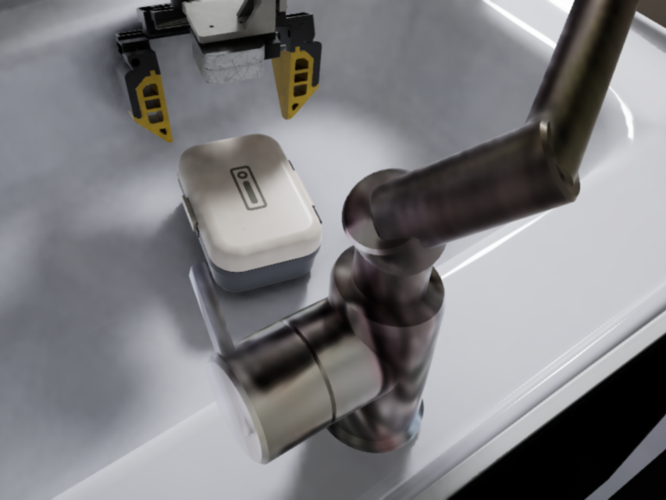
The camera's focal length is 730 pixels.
<question>Which is at a greater distance from the camera, the grey tap at pixel (365, 333) or the spot at pixel (111, 1)?</question>
<answer>spot at pixel (111, 1)</answer>
<question>Would you say the spot at pixel (83, 76) or the spot at pixel (319, 336) is farther from the camera?</question>
<answer>spot at pixel (83, 76)</answer>
<question>the depth at the spot at pixel (508, 252)? Use centimetres. Number only.</question>
<answer>42.9</answer>
<question>Pick the nearer of the spot at pixel (501, 141) and the spot at pixel (327, 200).</question>
<answer>spot at pixel (501, 141)</answer>
<question>Is the spot at pixel (488, 127) less than 30 cm away from where the picture was taken? (yes/no)</question>
<answer>no</answer>
<question>Estimate the real-world distance between the spot at pixel (501, 141) and the grey tap at pixel (365, 333). Use centimetres. Number only.</question>
<answer>9.5</answer>
